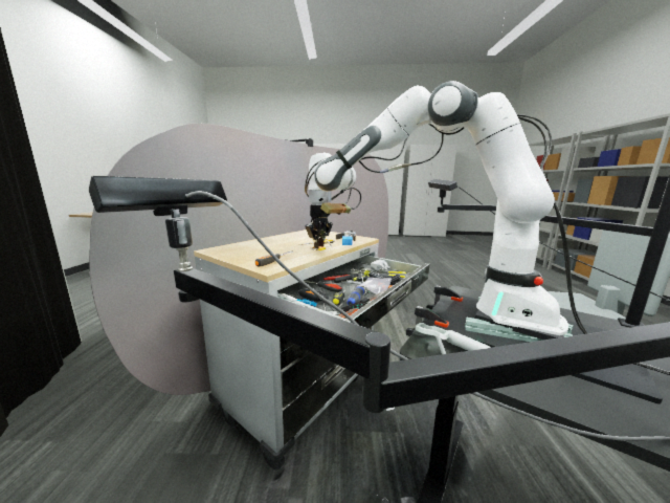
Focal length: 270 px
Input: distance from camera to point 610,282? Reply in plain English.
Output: I'd estimate 1.587 m.
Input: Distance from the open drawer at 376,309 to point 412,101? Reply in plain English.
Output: Roughly 0.617 m in a straight line.
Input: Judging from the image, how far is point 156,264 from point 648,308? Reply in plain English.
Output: About 2.412 m apart.
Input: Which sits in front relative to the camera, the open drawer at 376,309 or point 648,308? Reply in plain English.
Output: The open drawer at 376,309 sits closer.
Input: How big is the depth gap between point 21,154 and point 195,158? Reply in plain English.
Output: 0.277 m behind.
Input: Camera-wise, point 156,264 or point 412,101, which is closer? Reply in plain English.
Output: Point 412,101 is in front.
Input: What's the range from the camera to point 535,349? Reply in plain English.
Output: About 0.246 m from the camera.
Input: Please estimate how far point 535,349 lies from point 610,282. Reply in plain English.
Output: approx 1.985 m
